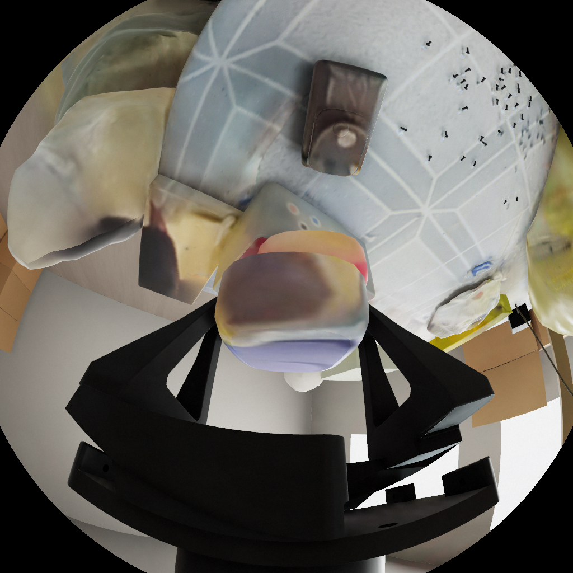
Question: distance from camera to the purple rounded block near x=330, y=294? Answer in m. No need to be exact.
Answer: 0.07 m

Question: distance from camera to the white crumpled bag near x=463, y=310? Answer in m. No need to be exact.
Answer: 0.33 m

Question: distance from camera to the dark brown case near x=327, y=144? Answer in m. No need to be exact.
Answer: 0.13 m

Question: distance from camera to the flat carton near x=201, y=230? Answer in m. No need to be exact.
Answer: 0.22 m

